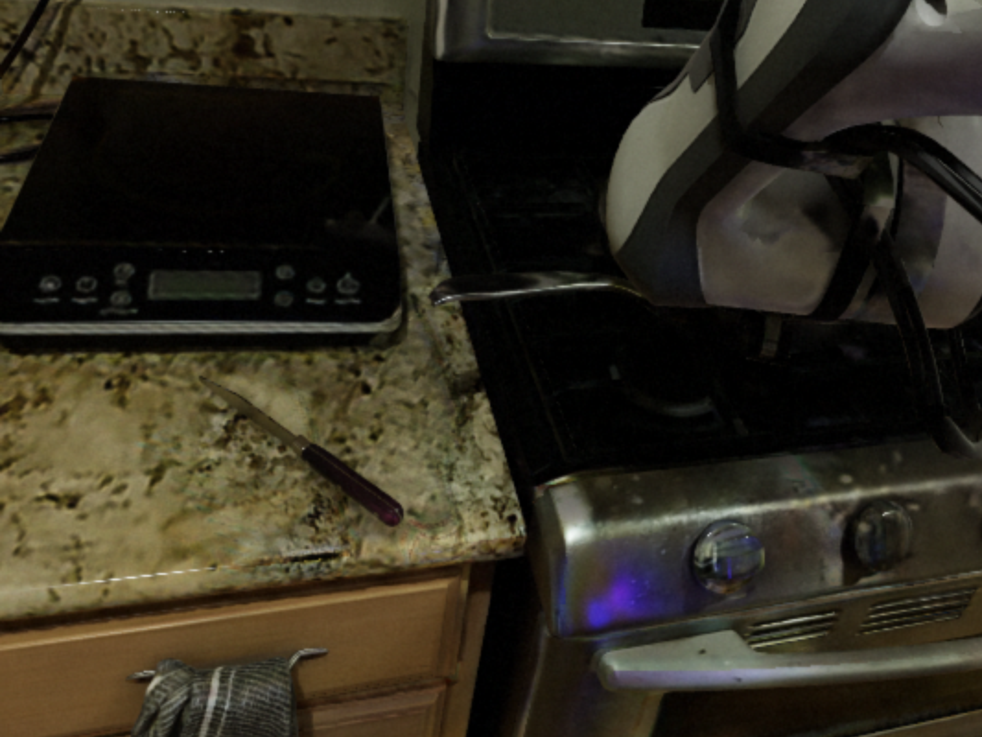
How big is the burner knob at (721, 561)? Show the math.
Real size: about 5.0 cm
Endpoints: (701, 582), (752, 530)
Size in pixels = sqrt((752 - 701)^2 + (582 - 530)^2) = 73 px
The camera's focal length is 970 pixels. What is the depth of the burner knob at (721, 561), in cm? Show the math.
Distance = focal length * real size / size in pixels = 970 * 5.0 / 73 = 66.4 cm
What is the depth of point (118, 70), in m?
1.02
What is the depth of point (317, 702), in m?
0.75
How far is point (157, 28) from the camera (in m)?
1.01
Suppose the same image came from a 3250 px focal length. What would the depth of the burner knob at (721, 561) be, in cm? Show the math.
Distance = focal length * real size / size in pixels = 3250 * 5.0 / 73 = 222.6 cm
